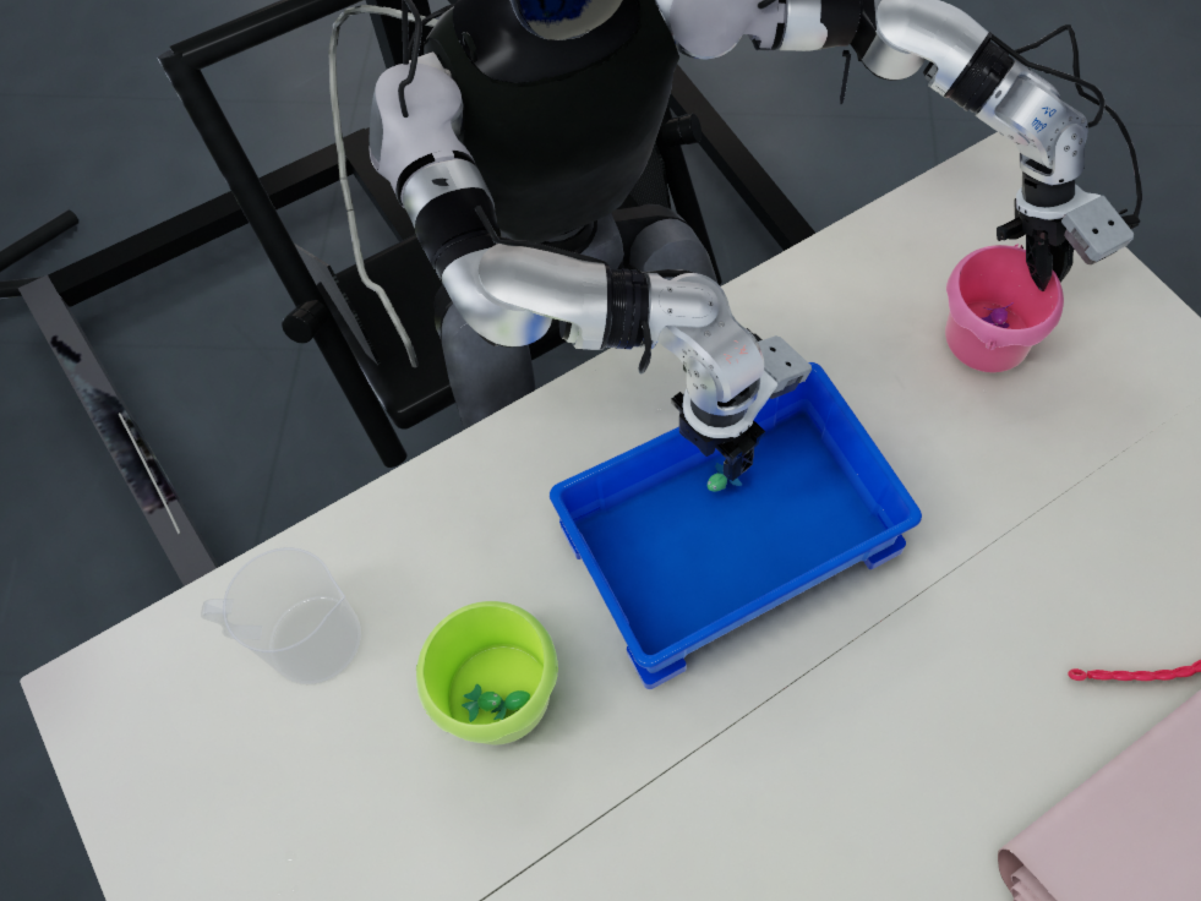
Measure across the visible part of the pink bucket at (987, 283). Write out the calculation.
Actual size ~ 11.4 cm
Edge pixels: (955, 265), (1035, 343)
Size in pixels = sqrt((1035 - 955)**2 + (343 - 265)**2) = 112 px
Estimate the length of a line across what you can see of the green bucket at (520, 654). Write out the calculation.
Actual size ~ 11.7 cm
Edge pixels: (462, 739), (510, 603)
Size in pixels = sqrt((510 - 462)**2 + (739 - 603)**2) = 144 px
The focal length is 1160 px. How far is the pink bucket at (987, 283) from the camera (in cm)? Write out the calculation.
Distance from the camera = focal length * actual size / size in pixels = 1160 * 11.4 / 112 = 118.1 cm
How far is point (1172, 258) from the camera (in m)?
2.265
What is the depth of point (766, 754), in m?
1.042
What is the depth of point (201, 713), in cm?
105.2
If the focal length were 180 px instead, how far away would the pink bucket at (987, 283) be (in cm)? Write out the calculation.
Distance from the camera = focal length * actual size / size in pixels = 180 * 11.4 / 112 = 18.3 cm
